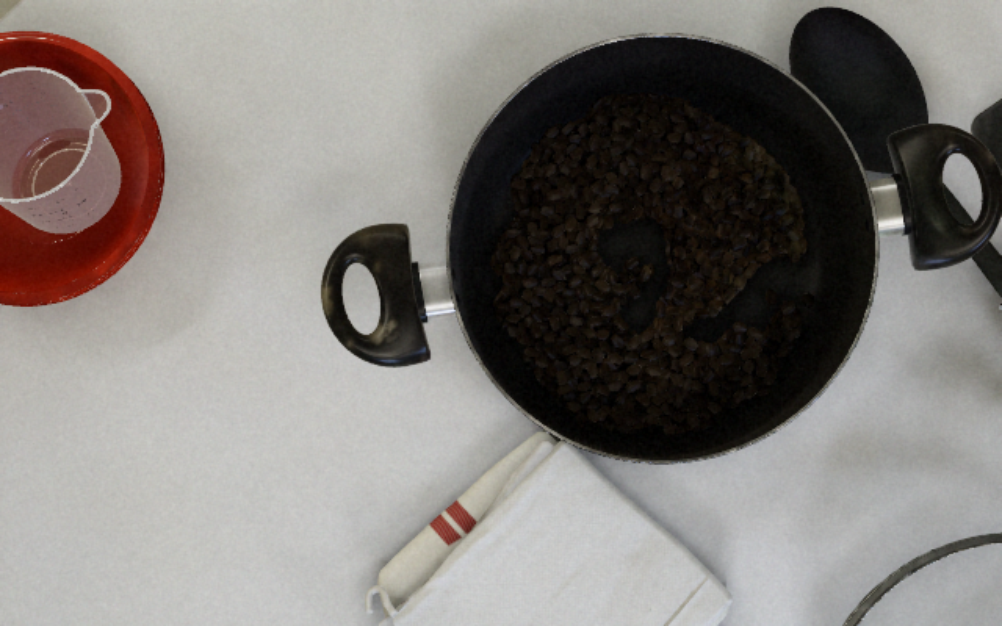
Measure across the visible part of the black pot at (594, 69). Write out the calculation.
True span ≈ 25.4 cm
Edges: (523, 84), (806, 408)
Apparent span = √((806 - 523)² + (408 - 84)²) = 430 px
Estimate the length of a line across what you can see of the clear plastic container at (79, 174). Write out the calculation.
True span ≈ 9.8 cm
Edges: (60, 73), (60, 233)
Apparent span = 233 - 73 = 160 px
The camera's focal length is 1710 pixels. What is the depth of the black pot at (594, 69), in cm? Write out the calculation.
Distance = focal length × true span / apparent span = 1710 × 25.4 / 430 = 101.0 cm
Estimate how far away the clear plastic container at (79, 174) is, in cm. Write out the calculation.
Distance = focal length × true span / apparent span = 1710 × 9.8 / 160 = 104.7 cm
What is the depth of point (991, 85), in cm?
106.6
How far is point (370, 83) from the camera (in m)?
1.08
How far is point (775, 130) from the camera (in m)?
1.05
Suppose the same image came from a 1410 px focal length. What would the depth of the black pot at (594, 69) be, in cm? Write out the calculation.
Distance = focal length × true span / apparent span = 1410 × 25.4 / 430 = 83.3 cm
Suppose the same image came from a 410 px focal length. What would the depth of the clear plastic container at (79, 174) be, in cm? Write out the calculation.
Distance = focal length × true span / apparent span = 410 × 9.8 / 160 = 25.1 cm
